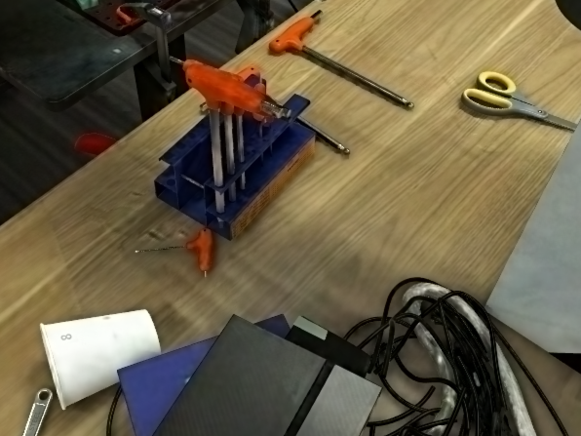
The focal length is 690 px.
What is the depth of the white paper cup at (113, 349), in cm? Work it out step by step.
Actual span ≈ 11.1 cm
Edges: (49, 367), (157, 338)
Span in the image = √((157 - 49)² + (367 - 338)²) = 112 px
Distance = focal length × actual span / span in the image = 690 × 11.1 / 112 = 68.4 cm
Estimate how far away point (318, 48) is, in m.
1.074
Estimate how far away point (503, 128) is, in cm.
95.1
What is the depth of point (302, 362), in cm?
61.0
